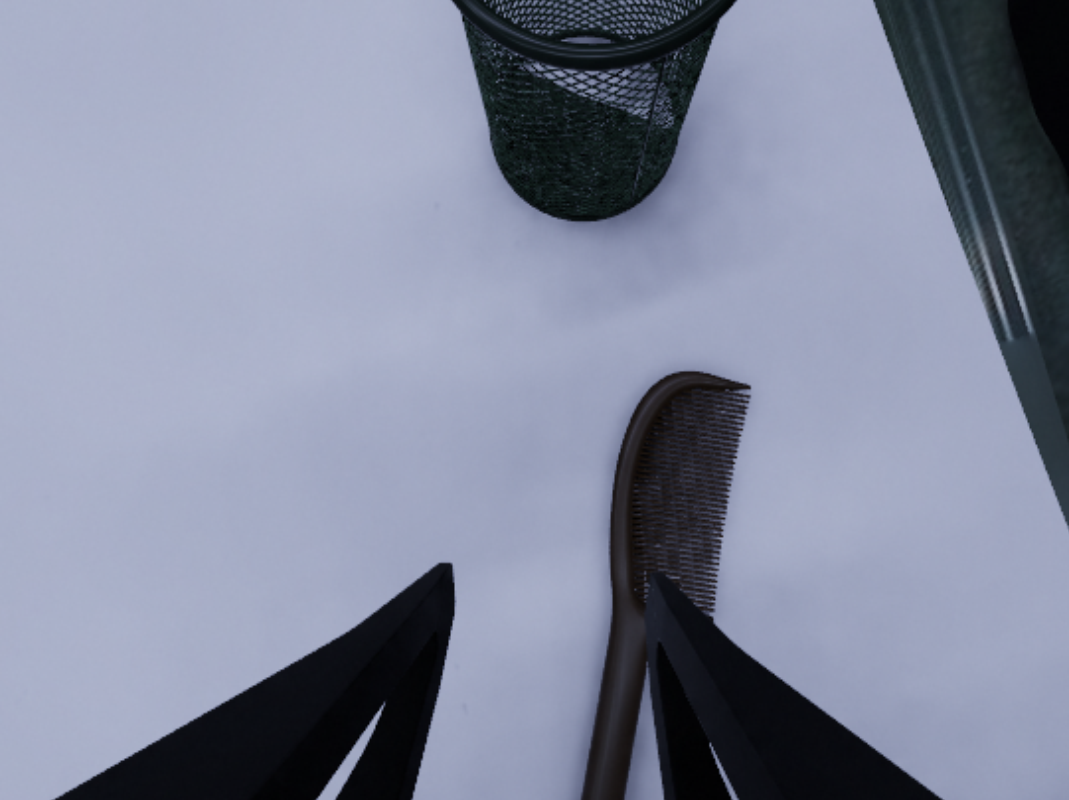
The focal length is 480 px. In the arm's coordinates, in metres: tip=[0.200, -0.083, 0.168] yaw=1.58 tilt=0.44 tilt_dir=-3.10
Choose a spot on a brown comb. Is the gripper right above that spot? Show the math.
Brown comb: at (607, 725)
Where the gripper would land: (562, 512)
Error right in the image ≈ 0.023 m
Error up in the image ≈ -0.086 m
Image right, in the arm's axes = (cos(yaw), sin(yaw)) = (cos(1.58), sin(1.58)) = (-0.009, 1.000)
Image up, in the arm's axes = (-sin(yaw), cos(yaw)) = (-1.000, -0.009)
Move = error right · image right + error up · image up = 0.023 · (-0.009, 1.000) + (-0.086) · (-1.000, -0.009) = (0.086, 0.024) m
Target = tip + move = (0.200, -0.083) + (0.086, 0.024) = (0.286, -0.059) m
Distance to move = √(0.086² + 0.024²) = 0.089 m
Lined up (within 0.02 m)? 0.089 ≥ 0.02, so no
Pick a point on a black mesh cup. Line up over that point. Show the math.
Black mesh cup: at (696, 32)
Where the gripper would land: (562, 512)
Error right in the image ≈ 0.029 m
Error up in the image ≈ 0.137 m
Image right, in the arm's axes = (cos(yaw), sin(yaw)) = (cos(1.58), sin(1.58)) = (-0.009, 1.000)
Image up, in the arm's axes = (-sin(yaw), cos(yaw)) = (-1.000, -0.009)
Move = error right · image right + error up · image up = 0.029 · (-0.009, 1.000) + 0.137 · (-1.000, -0.009) = (-0.137, 0.028) m
Target = tip + move = (0.200, -0.083) + (-0.137, 0.028) = (0.063, -0.055) m
Distance to move = √((-0.137)² + 0.028²) = 0.140 m
Lined up before moving (within 0.02 m)? 0.140 ≥ 0.02, so no
